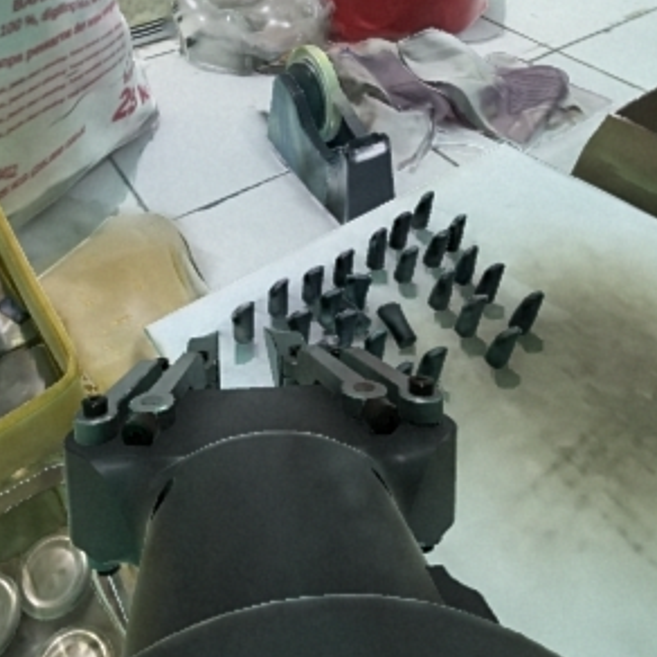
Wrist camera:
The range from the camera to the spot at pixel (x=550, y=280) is thirty-one centimetres.
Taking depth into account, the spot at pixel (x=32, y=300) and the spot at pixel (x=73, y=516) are twenty centimetres apart.
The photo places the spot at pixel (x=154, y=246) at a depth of forty-one centimetres.
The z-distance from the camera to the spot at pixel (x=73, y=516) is eleven centimetres.
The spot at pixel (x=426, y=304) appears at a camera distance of twenty-nine centimetres.
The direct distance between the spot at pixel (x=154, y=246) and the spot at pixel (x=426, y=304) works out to twenty-four centimetres.
